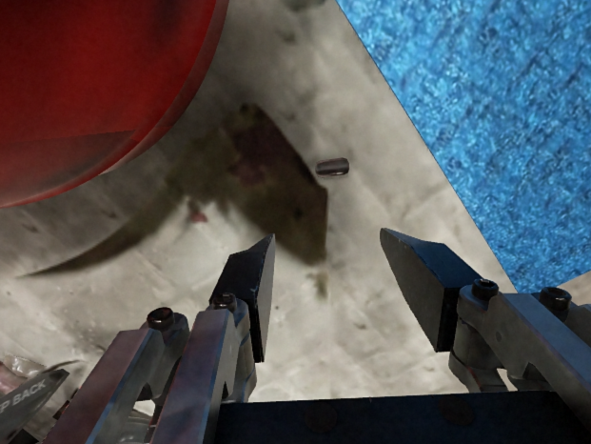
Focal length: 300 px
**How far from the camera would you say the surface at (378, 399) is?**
about 4 cm

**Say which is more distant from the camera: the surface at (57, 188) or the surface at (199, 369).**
the surface at (57, 188)

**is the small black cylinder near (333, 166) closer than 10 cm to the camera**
no

